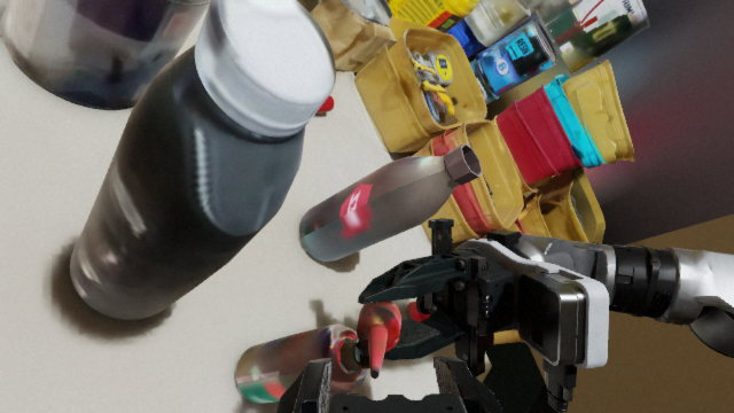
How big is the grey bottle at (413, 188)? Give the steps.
Physical size ~ 19.3 cm
Opposite edges: (303, 244), (477, 157)
Size in pixels = sqrt((477 - 303)**2 + (244 - 157)**2) = 195 px
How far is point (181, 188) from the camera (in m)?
0.144
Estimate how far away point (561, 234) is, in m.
0.702
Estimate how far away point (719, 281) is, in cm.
29.9
